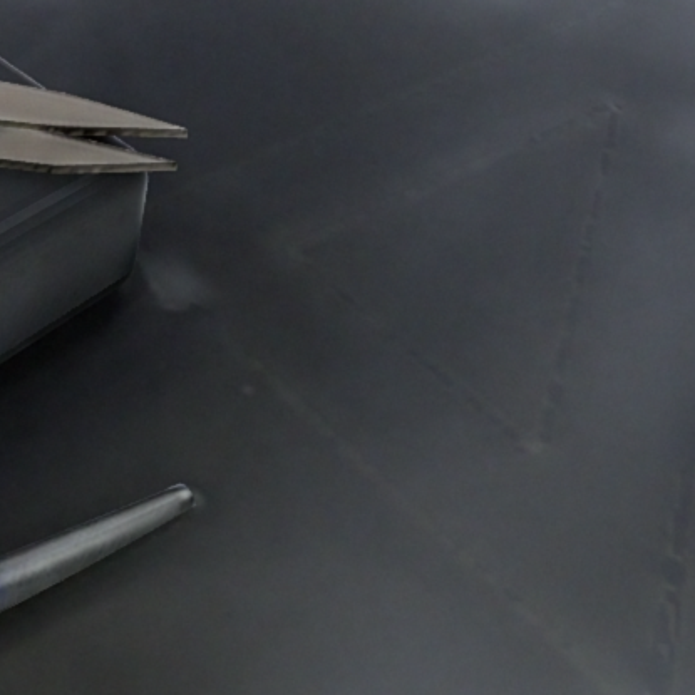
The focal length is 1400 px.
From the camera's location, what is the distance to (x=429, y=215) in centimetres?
26.4

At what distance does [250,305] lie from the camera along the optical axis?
237 millimetres

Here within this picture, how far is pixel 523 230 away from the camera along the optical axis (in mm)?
267

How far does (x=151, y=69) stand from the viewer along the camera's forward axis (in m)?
0.280

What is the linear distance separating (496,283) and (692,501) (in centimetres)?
5.4

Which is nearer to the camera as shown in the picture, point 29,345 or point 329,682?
point 329,682

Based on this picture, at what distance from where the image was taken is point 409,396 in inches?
9.02

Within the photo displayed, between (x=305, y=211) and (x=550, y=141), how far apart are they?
2.40 inches

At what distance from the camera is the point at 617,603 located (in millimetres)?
207

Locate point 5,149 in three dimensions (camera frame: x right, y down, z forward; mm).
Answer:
(-50, -29, 205)

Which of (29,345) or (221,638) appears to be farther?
(29,345)

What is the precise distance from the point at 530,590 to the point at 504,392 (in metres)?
0.040

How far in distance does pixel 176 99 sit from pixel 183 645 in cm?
12.5

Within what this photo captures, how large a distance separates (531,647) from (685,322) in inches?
3.27

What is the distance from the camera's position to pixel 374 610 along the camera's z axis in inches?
7.76

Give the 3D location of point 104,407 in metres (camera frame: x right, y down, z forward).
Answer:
(-0.037, 0.009, 0.214)

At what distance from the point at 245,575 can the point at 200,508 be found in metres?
0.013

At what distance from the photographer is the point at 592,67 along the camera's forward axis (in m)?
0.313

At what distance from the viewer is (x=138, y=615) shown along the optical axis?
0.618ft

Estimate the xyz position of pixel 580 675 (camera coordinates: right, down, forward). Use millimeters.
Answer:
(33, 46, 196)
